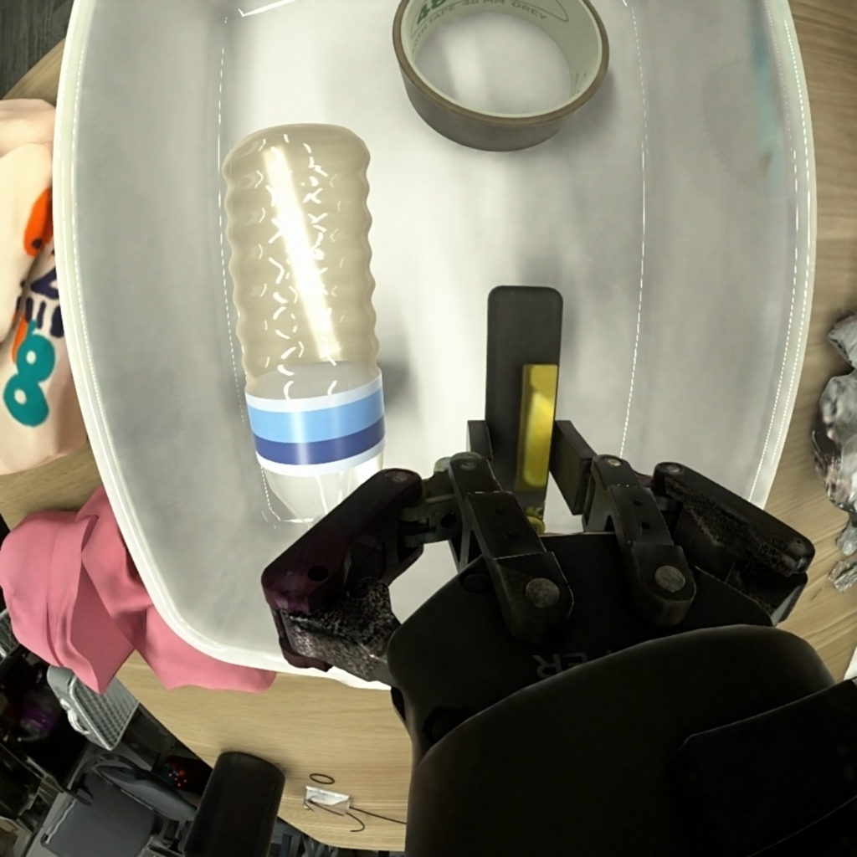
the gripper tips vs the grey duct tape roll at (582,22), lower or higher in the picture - Lower
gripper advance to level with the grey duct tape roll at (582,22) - 0.016 m
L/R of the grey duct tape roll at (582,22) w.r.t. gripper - Right
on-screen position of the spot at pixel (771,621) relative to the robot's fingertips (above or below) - Below
